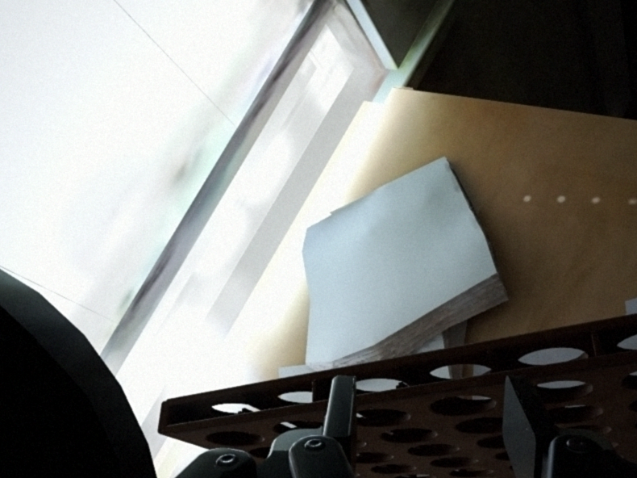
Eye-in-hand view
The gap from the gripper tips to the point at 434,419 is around 6.4cm.
